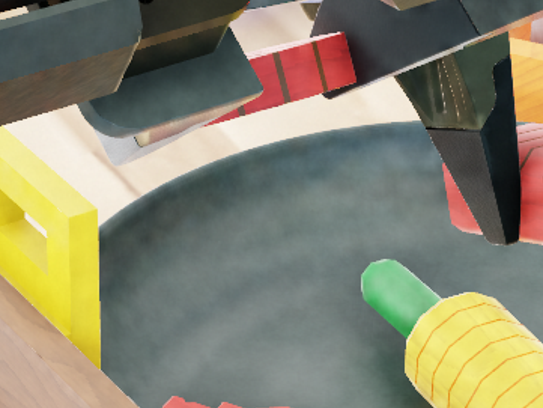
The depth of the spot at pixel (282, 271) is 68.1 cm.
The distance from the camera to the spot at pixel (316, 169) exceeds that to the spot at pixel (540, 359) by 9.7 cm.
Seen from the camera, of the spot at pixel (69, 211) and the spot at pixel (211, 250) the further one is the spot at pixel (211, 250).
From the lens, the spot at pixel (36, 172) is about 48.4 cm away.
